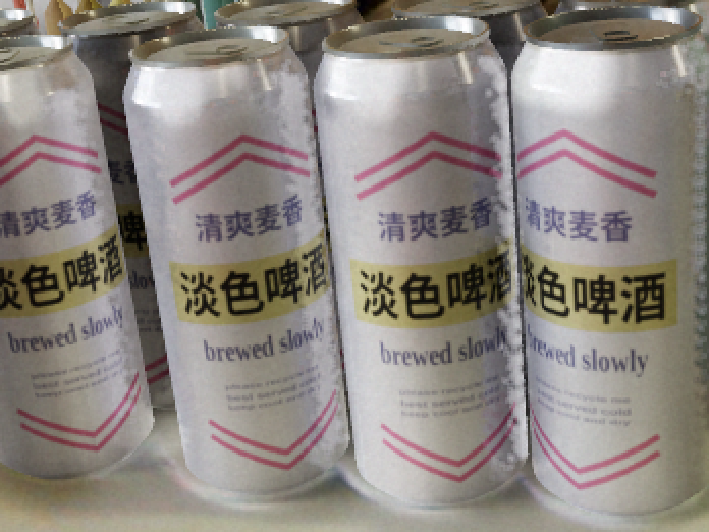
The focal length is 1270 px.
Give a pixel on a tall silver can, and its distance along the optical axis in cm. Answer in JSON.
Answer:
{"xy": [229, 355], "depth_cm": 43.5}

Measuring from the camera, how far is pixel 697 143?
0.379 m

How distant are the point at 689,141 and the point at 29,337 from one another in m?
0.240

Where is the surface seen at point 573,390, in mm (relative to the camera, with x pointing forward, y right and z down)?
(408, 71, 40)

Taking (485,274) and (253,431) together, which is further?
(253,431)

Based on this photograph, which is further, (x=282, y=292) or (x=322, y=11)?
(x=322, y=11)

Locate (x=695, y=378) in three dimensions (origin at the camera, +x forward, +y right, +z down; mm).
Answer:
(406, 109, 36)

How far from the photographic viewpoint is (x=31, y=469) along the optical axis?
481 mm

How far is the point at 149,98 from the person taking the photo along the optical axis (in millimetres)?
409

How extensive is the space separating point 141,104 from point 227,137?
3.1cm

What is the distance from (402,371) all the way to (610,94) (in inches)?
4.54

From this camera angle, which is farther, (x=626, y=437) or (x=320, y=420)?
(x=320, y=420)

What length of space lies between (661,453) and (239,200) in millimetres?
159

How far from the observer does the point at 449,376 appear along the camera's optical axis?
418mm

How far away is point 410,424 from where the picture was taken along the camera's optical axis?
1.400 feet

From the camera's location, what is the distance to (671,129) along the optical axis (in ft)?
1.219

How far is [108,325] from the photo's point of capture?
1.548 feet

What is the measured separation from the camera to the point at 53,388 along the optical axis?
1.530 feet
